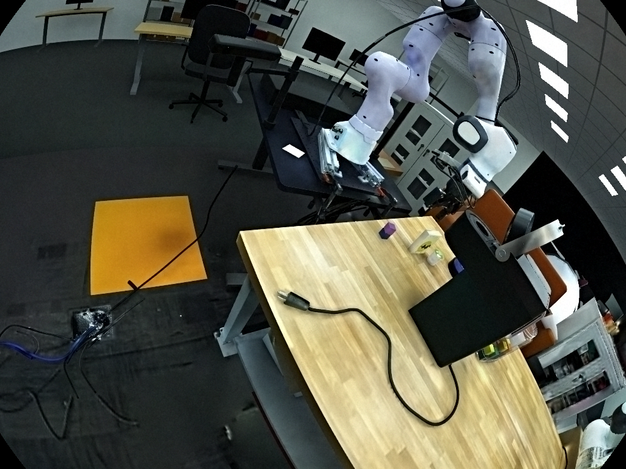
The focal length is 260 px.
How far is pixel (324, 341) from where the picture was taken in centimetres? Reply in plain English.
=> It's about 46.3 cm away.
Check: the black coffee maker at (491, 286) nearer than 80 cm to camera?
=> Yes.
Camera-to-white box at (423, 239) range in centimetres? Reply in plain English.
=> Estimated at 75.7 cm.
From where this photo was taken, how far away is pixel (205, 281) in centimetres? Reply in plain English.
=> About 119.8 cm.
